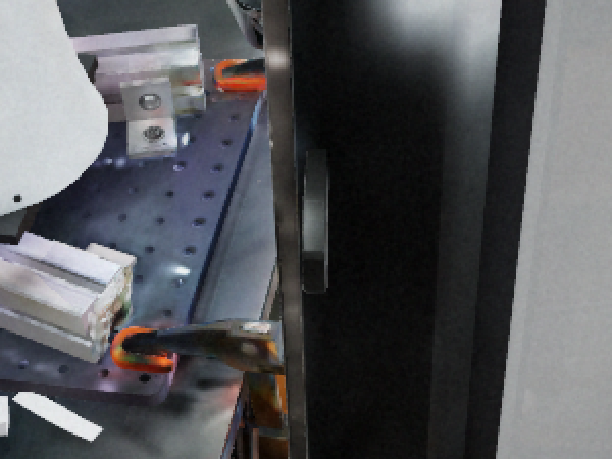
**Question:** Where along the depth axis is pixel (64, 158), counting from the camera?
**Answer:** about 944mm

**Question:** Where along the depth axis is pixel (370, 370), counting from the camera?
**Answer:** about 329mm

**Question:** Where along the depth axis is pixel (72, 13), counting from the camera?
**Answer:** about 1181mm

**Question:** Where along the depth axis is pixel (280, 243), counting from the camera?
**Answer:** about 304mm

